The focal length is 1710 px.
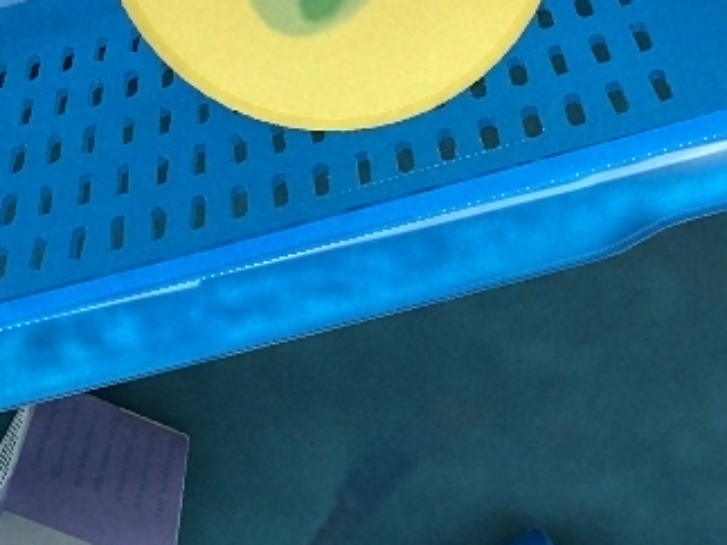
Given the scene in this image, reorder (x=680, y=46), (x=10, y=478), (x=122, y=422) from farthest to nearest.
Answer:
1. (x=122, y=422)
2. (x=10, y=478)
3. (x=680, y=46)

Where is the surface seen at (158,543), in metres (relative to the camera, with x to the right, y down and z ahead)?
(-0.046, 0.061, 0.385)

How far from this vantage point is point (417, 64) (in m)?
0.151

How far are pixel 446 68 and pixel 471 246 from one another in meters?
0.142

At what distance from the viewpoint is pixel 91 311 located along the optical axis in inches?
11.64

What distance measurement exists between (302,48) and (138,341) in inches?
6.12

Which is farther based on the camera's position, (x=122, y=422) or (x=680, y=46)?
(x=122, y=422)

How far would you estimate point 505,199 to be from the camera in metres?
0.288

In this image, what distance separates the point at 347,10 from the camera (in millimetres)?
149

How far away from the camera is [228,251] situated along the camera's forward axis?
0.297 meters

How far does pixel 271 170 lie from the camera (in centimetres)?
31.3

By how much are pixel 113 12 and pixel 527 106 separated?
0.110 metres

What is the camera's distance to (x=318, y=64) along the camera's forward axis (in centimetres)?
15.1

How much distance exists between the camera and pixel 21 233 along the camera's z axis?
1.043 ft

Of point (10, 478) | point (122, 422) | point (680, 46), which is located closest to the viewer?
point (680, 46)

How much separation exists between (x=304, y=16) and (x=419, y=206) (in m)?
0.144

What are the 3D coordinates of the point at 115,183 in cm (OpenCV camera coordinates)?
(-4.7, -1.7, 32.3)

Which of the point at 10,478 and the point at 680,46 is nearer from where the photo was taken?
the point at 680,46

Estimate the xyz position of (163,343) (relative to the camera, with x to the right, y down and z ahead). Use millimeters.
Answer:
(-35, 12, 299)

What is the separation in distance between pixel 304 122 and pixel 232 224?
0.492ft

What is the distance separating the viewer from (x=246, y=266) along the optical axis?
11.52 inches

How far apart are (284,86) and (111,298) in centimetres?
15.0
